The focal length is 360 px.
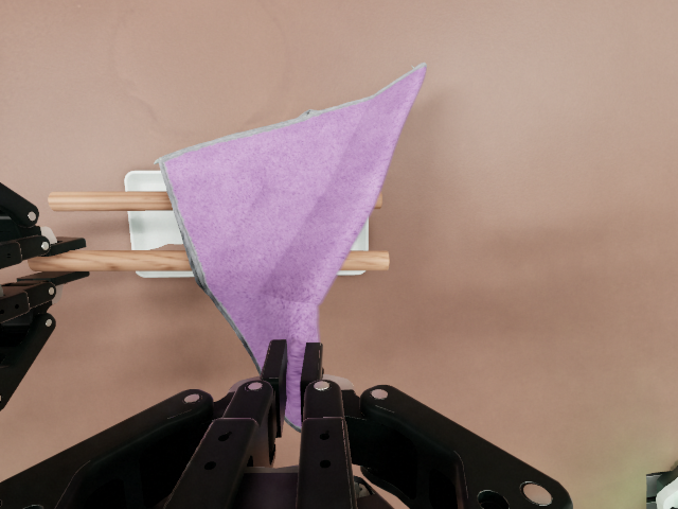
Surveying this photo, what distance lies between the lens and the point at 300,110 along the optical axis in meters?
0.356

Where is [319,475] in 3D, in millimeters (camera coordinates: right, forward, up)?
(-4, 76, -46)

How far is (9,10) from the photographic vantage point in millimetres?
329

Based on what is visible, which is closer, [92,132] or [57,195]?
[57,195]

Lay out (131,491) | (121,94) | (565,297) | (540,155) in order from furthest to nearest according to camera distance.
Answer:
1. (565,297)
2. (540,155)
3. (121,94)
4. (131,491)

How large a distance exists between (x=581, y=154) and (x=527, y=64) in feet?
0.358

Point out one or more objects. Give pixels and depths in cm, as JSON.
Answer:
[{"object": "purple towel", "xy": [292, 179], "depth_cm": 25.5}]

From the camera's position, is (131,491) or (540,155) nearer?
(131,491)

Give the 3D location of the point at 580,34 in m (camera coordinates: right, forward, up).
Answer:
(0.238, 0.355, 0.217)

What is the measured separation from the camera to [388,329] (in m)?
0.403

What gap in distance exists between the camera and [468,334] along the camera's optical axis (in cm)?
40.9

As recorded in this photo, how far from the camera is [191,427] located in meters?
0.106

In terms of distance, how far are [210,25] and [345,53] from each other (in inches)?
5.13

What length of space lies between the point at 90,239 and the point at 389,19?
0.370m

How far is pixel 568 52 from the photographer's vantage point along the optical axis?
1.175ft

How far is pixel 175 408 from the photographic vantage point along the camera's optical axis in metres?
0.106

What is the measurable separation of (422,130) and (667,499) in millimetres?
533

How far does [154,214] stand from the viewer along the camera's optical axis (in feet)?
1.205
